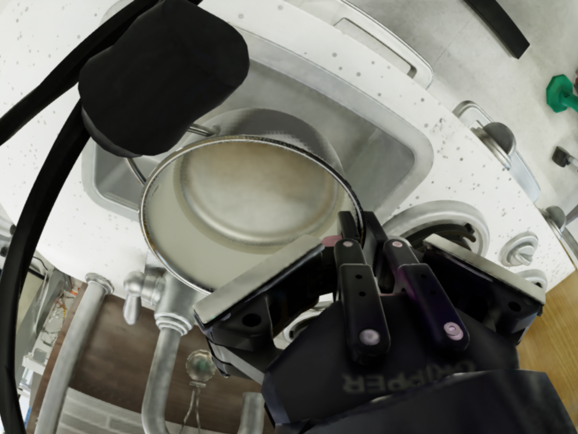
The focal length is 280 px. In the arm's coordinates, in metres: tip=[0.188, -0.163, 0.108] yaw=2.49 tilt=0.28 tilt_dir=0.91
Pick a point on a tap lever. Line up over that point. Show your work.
Tap lever: pixel (133, 311)
Where the gripper would land: (336, 139)
Gap right in the picture ~ -0.200 m
Gap up in the picture ~ -0.111 m
Picture right, in the arm's axes = (cos(yaw), sin(yaw)) = (cos(2.49), sin(2.49)) = (-0.795, 0.606)
Picture up, in the arm's axes = (-sin(yaw), cos(yaw)) = (-0.606, -0.795)
Move = gap right * picture right + gap up * picture up = -0.200 * (-0.795, 0.606) + (-0.111) * (-0.606, -0.795) = (0.226, -0.033) m
Goal = tip + move = (0.188, -0.163) + (0.226, -0.033) = (0.414, -0.196) m
Length of the move = sqrt(0.226**2 + (-0.033)**2) = 0.228 m
Lined up to begin with (within 0.02 m)? 0.228 >= 0.02, so no
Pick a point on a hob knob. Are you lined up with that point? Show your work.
Hob knob: pixel (516, 258)
Where the gripper would land: (336, 139)
Gap right in the picture ~ 0.200 m
Gap up in the picture ~ -0.076 m
Picture right, in the arm's axes = (cos(yaw), sin(yaw)) = (cos(2.49), sin(2.49)) = (-0.795, 0.606)
Picture up, in the arm's axes = (-sin(yaw), cos(yaw)) = (-0.606, -0.795)
Move = gap right * picture right + gap up * picture up = 0.200 * (-0.795, 0.606) + (-0.076) * (-0.606, -0.795) = (-0.113, 0.182) m
Goal = tip + move = (0.188, -0.163) + (-0.113, 0.182) = (0.075, 0.019) m
Length of the move = sqrt((-0.113)**2 + 0.182**2) = 0.214 m
Lined up (within 0.02 m)? 0.214 >= 0.02, so no
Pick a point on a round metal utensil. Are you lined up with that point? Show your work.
Round metal utensil: pixel (201, 364)
Where the gripper would land: (336, 139)
Gap right in the picture ~ -0.147 m
Gap up in the picture ~ -0.198 m
Picture right, in the arm's axes = (cos(yaw), sin(yaw)) = (cos(2.49), sin(2.49)) = (-0.795, 0.606)
Picture up, in the arm's axes = (-sin(yaw), cos(yaw)) = (-0.606, -0.795)
Move = gap right * picture right + gap up * picture up = -0.147 * (-0.795, 0.606) + (-0.198) * (-0.606, -0.795) = (0.237, 0.068) m
Goal = tip + move = (0.188, -0.163) + (0.237, 0.068) = (0.425, -0.095) m
Length of the move = sqrt(0.237**2 + 0.068**2) = 0.247 m
Lined up (within 0.02 m)? 0.247 >= 0.02, so no
